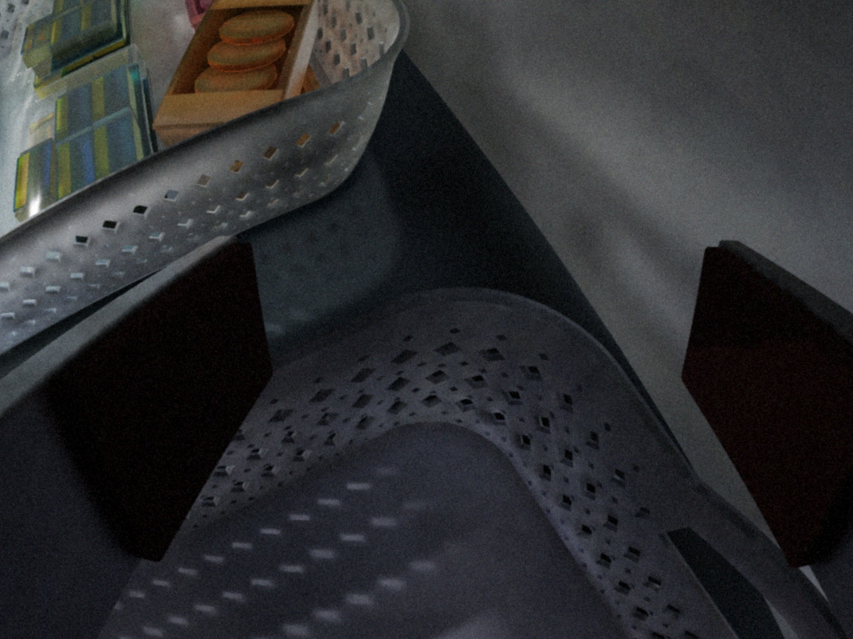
Side offset from my fingertips to the eraser packet near (52,18)?
Answer: Left: 23.5cm
For the fingers to point straight at the spot at (140,162), how much horizontal and vertical travel is needed?
Answer: Left: 9.1cm and up: 2.1cm
How much does the wrist need to advance for the fingertips to be even with the eraser packet near (52,18)?
Answer: 15.8cm
what is distance of the spot at (140,162) to the camera
Answer: 11.5cm
